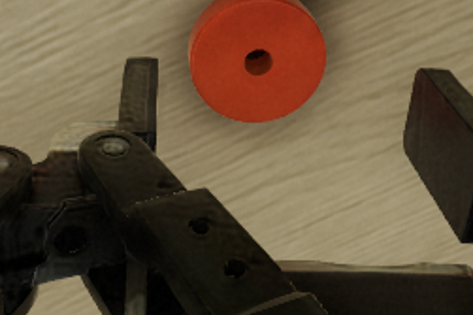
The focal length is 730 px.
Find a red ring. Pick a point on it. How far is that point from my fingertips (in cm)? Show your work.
Where the fingertips would meet: pixel (280, 91), depth ≈ 17.2 cm
Red ring: pixel (300, 36), depth ≈ 18.9 cm
Forward = object depth − fingertip depth = 18.9 − 17.2 = 1.7 cm
Right of the fingertips ≈ 0.8 cm
Down from the fingertips ≈ -1.4 cm
Straight-line distance = √(forward² + right² + down²) = √(1.7² + 0.8² + (-1.4)²) = 2.3 cm
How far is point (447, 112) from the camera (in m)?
0.148
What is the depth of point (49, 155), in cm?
12.6
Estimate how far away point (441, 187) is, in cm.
15.0
